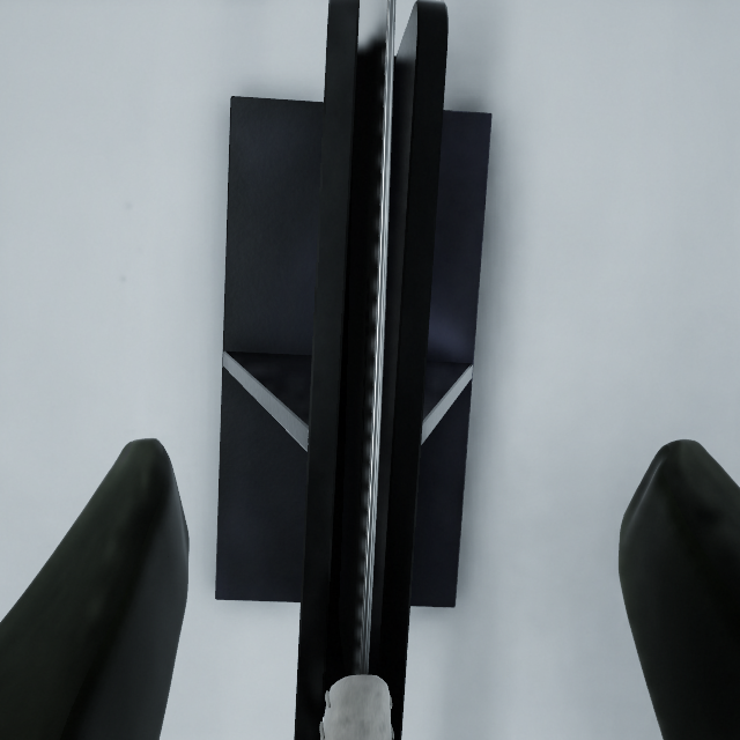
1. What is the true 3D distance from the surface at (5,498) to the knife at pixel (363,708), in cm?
Around 17.9 centimeters, point to point.
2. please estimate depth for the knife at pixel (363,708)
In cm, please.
Roughly 13.5 centimeters.
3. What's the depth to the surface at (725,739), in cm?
Looks like 7.9 centimeters.
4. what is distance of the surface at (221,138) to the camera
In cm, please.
25.7 centimeters.
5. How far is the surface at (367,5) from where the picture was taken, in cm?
16.1 centimeters or so.
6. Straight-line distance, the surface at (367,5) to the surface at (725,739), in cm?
Around 13.8 centimeters.
